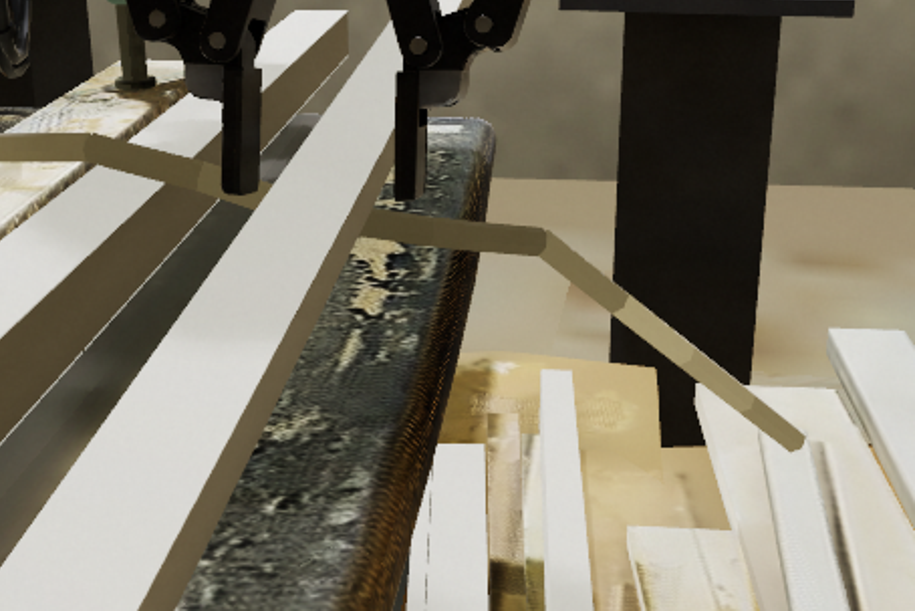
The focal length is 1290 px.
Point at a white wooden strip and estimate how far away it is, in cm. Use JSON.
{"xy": [575, 581], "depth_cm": 56.9}
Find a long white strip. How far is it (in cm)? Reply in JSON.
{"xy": [206, 398], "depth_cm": 26.0}
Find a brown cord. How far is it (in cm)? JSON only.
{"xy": [756, 410], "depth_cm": 48.9}
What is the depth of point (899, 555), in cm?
64.4
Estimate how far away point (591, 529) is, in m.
0.697
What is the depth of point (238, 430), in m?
0.259
